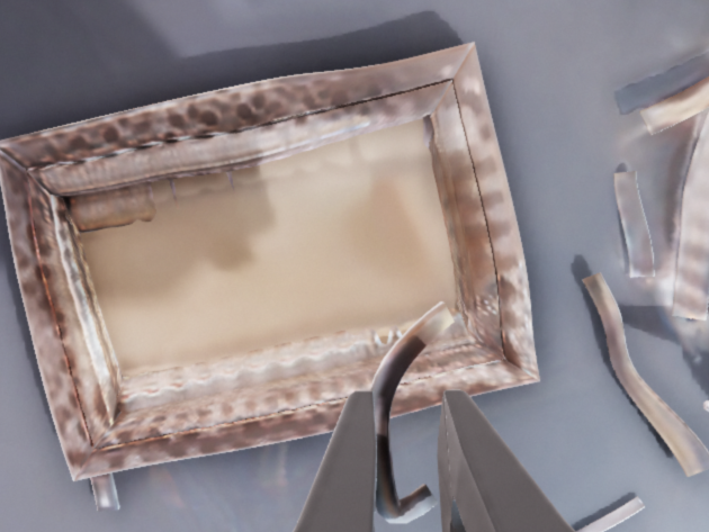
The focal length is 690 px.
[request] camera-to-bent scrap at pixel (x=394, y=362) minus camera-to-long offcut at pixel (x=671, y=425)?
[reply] -4.4 cm
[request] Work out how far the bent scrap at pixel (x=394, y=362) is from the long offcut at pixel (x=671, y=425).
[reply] 7.6 cm
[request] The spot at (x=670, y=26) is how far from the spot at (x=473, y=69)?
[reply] 4.4 cm
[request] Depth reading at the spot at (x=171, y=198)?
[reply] 13.7 cm
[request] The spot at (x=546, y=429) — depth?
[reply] 14.8 cm
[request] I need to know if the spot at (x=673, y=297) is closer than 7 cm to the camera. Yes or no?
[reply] no
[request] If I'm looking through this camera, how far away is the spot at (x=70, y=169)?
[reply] 13.2 cm
